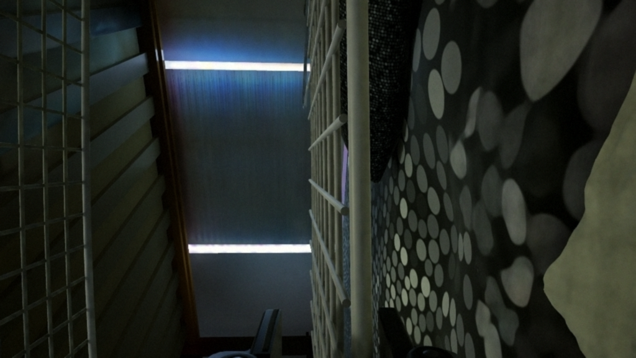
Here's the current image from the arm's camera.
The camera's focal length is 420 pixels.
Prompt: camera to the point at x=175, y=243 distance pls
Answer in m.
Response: It's 1.654 metres away.

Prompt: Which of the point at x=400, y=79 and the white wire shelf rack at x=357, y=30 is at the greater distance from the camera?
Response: The point at x=400, y=79 is more distant.

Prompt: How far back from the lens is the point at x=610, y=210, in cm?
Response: Roughly 19.3 centimetres from the viewpoint.

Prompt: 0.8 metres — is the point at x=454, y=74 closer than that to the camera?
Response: yes

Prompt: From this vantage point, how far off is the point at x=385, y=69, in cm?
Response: 60.1 centimetres or so.

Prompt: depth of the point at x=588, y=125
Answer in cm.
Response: 23.2 centimetres from the camera.

